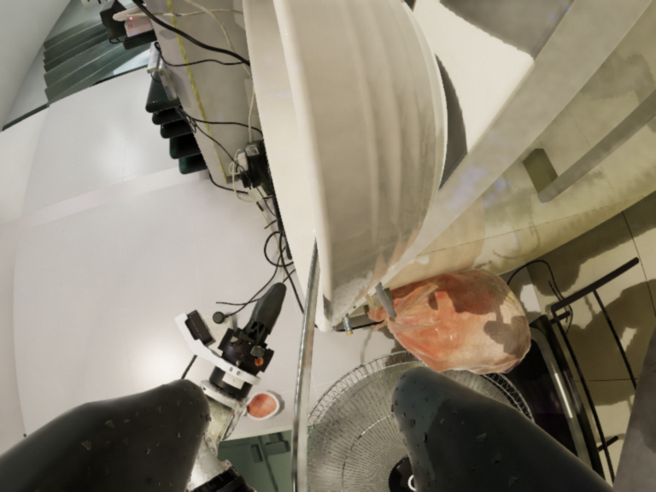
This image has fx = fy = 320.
The estimated depth of the silver fork @ [304, 358] from the camera is 0.060m.
The estimated depth of the spot at pixel [612, 146] from the camera is 0.108m.
The estimated depth of the spot at pixel [65, 219] from the camera is 0.999m.
The estimated depth of the spot at pixel [61, 202] from the camera is 1.021m.
